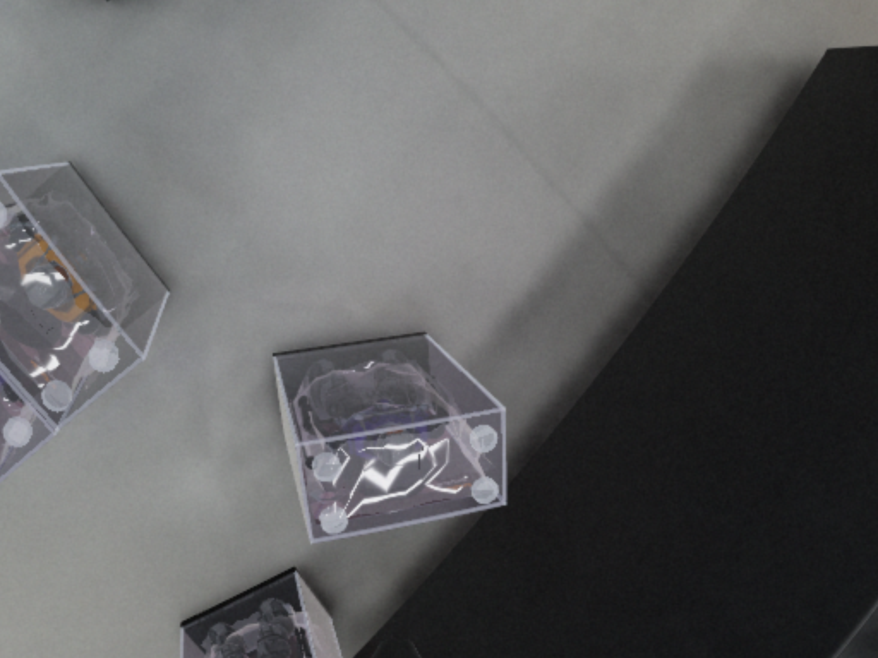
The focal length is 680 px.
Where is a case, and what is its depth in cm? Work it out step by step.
Position in the image: (381, 422)
Edges: (288, 449), (505, 413)
Size in the image = √((505 - 288)² + (449 - 413)²) = 220 px
Physical size ≈ 8.8 cm
Distance from the camera = focal length × physical size / size in the image = 680 × 8.8 / 220 = 27.2 cm
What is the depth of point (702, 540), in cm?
24.4
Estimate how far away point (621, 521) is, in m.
0.285
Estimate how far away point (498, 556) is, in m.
0.336
